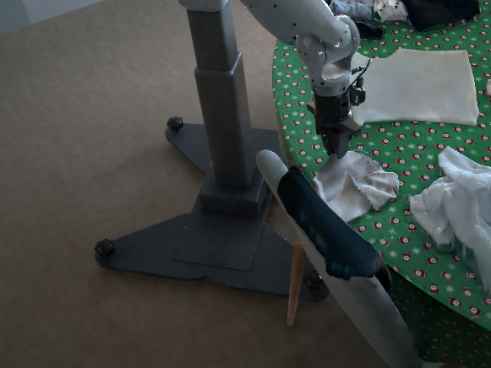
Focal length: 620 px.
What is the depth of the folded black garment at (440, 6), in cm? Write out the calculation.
Real size ≈ 19.3 cm
Edges: (405, 6), (479, 6)
Apparent size = 479 - 405 = 74 px
Depth = focal length * real size / apparent size = 620 * 19.3 / 74 = 161.7 cm
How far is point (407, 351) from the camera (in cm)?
122.8
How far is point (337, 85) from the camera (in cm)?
115.3
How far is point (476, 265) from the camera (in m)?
1.091
